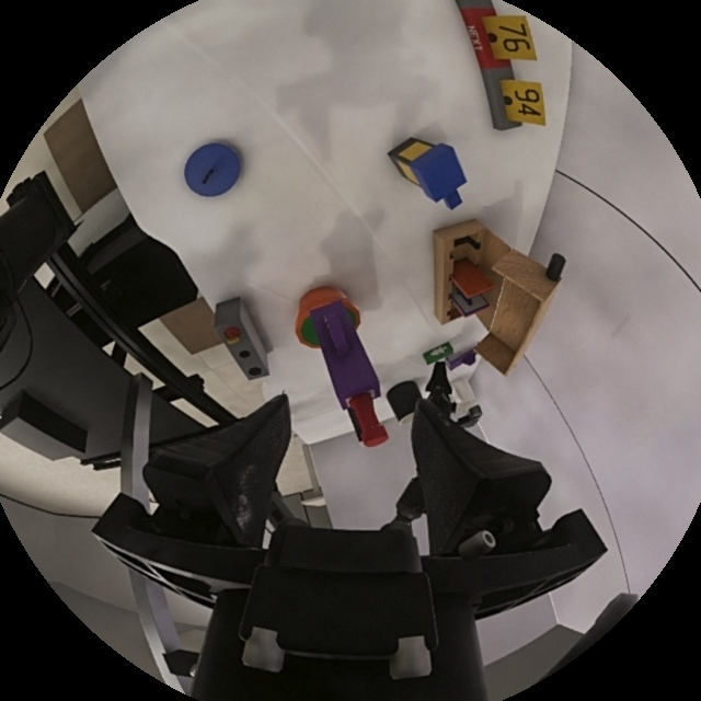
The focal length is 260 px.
Quick check: width of the purple plate located at (341, 349) in centimeters? Approximately 3.5 centimeters.
How far does the camera sit from the purple plate located at (341, 349) in centimeters? Close to 21.8 centimeters.
Need to know the nearer one: the blue boxy block or the grey box located at (250, 360). The blue boxy block is in front.
